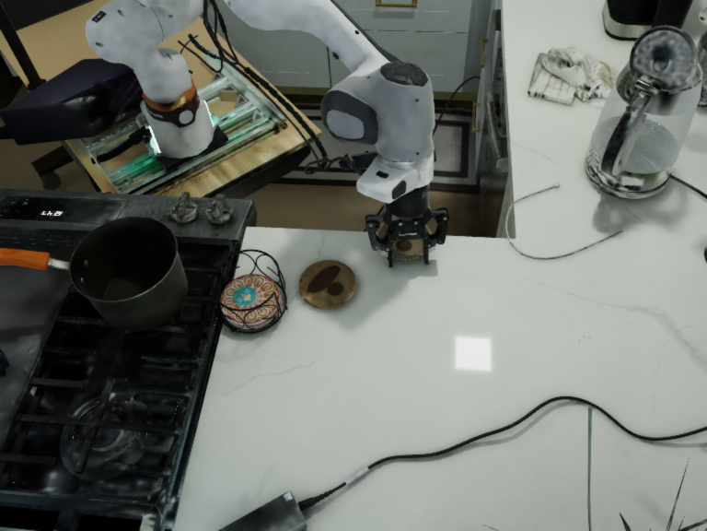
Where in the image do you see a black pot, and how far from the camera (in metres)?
[129, 262], 1.159 metres

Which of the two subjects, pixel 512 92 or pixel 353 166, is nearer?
pixel 353 166

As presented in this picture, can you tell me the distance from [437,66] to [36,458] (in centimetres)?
205.1

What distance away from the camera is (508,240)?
3.934 feet

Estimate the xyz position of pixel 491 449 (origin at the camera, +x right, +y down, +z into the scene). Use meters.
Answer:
(0.203, 0.271, 0.977)

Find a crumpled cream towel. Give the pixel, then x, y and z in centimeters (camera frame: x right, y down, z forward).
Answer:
(583, 67), at (48.8, -41.9, 140.6)

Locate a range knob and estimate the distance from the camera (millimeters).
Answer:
[182, 208], 1242 millimeters

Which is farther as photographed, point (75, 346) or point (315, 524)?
point (75, 346)

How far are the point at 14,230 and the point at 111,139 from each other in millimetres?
485

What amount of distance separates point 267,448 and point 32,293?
509 mm

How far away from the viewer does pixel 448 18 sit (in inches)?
93.30

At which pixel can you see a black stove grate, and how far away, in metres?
(178, 435), 0.990 metres

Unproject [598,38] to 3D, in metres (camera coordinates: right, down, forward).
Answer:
(0.568, -0.526, 1.533)

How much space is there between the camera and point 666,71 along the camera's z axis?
105.5 centimetres

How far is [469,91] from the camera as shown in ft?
8.670

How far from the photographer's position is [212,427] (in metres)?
1.017

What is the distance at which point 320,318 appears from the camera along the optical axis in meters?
1.123

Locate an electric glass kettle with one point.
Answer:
[669,102]

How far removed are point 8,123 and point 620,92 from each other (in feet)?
4.429

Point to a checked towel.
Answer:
(554, 88)

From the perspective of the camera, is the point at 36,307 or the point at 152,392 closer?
the point at 152,392

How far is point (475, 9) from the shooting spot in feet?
7.714

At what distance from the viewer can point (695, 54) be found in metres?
1.020
